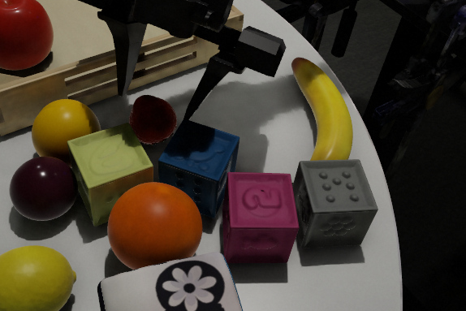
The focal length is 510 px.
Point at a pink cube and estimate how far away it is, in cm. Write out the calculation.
Location: (264, 226)
Edges: (260, 172), (260, 263)
Span in pixels = 263 - 172 = 91 px
Real span ≈ 7.5 cm
Distance from the camera = focal length × real span / span in pixels = 510 × 7.5 / 91 = 42.0 cm
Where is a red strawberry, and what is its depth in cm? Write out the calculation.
Location: (162, 120)
Edges: (130, 113), (175, 128)
Span in pixels = √((175 - 130)² + (128 - 113)²) = 47 px
Real span ≈ 4.5 cm
Distance from the camera = focal length × real span / span in pixels = 510 × 4.5 / 47 = 48.8 cm
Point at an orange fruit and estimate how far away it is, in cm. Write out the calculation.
Location: (162, 220)
Edges: (108, 233), (199, 212)
Span in pixels = √((199 - 108)² + (233 - 212)²) = 93 px
Real span ≈ 6.9 cm
Distance from the camera = focal length × real span / span in pixels = 510 × 6.9 / 93 = 37.8 cm
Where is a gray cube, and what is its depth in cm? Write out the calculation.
Location: (338, 187)
Edges: (333, 160), (338, 246)
Span in pixels = √((338 - 333)² + (246 - 160)²) = 86 px
Real span ≈ 7.5 cm
Distance from the camera = focal length × real span / span in pixels = 510 × 7.5 / 86 = 44.5 cm
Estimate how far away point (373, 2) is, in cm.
215.5
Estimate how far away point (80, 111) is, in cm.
44.8
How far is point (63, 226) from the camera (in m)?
0.428
